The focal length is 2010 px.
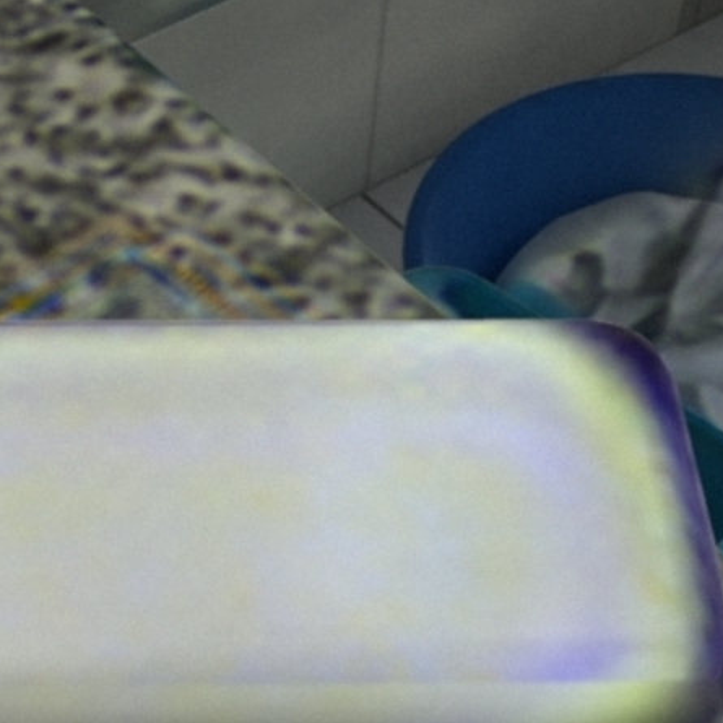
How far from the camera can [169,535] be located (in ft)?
0.204

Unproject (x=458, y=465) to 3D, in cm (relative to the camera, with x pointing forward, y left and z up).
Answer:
(6.5, -0.3, -0.3)

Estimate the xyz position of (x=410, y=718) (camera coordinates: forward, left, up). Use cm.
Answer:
(6.0, -0.1, -1.1)

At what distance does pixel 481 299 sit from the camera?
1119 millimetres

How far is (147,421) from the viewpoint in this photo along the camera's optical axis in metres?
0.065

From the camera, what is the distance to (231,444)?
0.065m

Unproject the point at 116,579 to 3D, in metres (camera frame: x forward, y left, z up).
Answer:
(0.061, 0.007, -0.007)

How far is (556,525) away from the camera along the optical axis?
2.51 inches

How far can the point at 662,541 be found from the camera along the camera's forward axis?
64 mm

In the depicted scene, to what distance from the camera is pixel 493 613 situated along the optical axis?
0.201 feet

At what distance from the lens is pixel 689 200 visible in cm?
137.1

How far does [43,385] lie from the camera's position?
0.217 ft
